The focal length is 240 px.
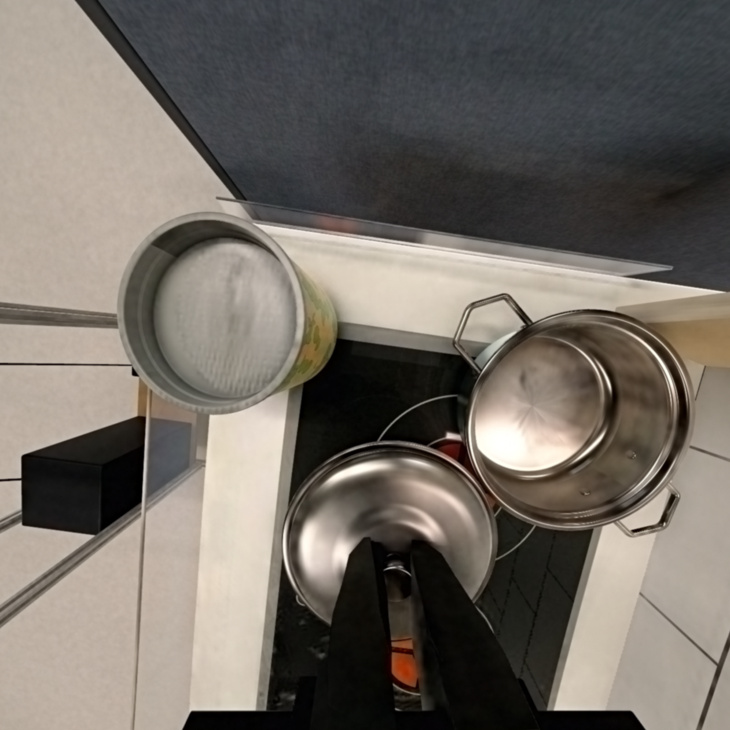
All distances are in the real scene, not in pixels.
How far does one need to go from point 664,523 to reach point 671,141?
301mm

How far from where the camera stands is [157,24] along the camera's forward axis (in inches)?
6.76

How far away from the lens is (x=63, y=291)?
79.9cm

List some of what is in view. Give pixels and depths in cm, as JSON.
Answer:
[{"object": "silver metal pot", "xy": [525, 436], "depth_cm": 13.9}, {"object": "tin can", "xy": [215, 275], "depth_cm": 8.9}]

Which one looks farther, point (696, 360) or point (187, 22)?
point (187, 22)

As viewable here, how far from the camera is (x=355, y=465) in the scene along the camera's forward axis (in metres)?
0.095

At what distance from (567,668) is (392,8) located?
0.434 metres

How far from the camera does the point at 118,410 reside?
0.842m

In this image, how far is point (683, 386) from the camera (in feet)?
0.346

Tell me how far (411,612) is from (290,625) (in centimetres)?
12.2

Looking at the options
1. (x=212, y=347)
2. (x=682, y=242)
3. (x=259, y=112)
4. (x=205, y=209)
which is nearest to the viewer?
(x=212, y=347)

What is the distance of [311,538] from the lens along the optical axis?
0.095 m

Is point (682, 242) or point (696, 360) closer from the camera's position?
point (696, 360)

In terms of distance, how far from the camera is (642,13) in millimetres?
138

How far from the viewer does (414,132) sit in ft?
0.748

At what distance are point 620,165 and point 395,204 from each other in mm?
230

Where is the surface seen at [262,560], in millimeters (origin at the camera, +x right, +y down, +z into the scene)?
(-65, 123, 153)

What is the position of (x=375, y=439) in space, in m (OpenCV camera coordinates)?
(0.006, 0.042, 0.140)
